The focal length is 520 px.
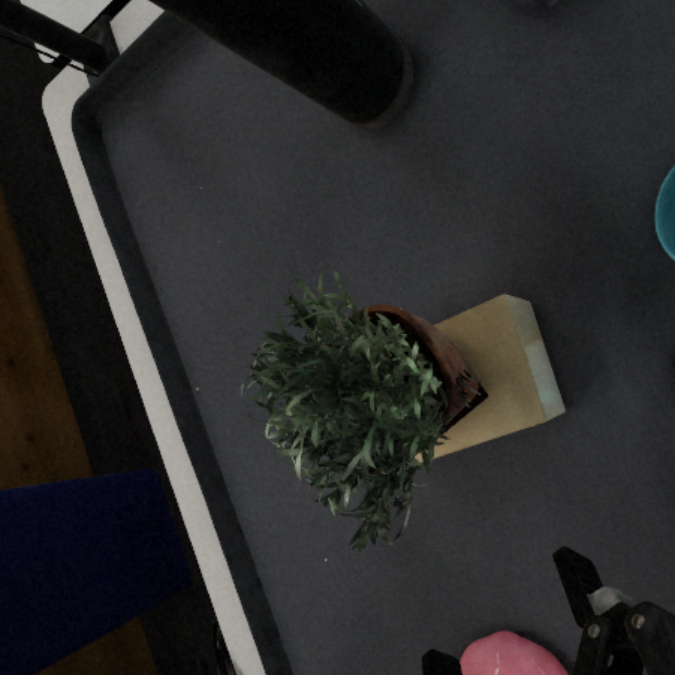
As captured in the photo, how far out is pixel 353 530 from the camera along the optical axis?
466mm

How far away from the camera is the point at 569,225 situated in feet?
1.166

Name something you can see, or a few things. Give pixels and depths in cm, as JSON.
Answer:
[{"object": "potted plant", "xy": [386, 413], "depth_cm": 24.0}, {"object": "cream box", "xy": [532, 385], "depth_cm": 31.1}]

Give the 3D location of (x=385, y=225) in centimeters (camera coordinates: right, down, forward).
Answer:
(4.9, -8.4, 45.0)

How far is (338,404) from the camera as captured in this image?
258mm

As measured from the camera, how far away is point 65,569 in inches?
61.23

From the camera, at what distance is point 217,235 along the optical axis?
1.852 feet

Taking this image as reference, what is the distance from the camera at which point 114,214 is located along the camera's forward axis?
63.6cm

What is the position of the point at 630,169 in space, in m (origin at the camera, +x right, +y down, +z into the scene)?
(0.199, -0.111, 0.331)

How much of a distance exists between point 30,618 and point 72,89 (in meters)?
1.312

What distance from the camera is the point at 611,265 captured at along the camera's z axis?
0.335 meters

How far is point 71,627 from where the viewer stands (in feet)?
4.913
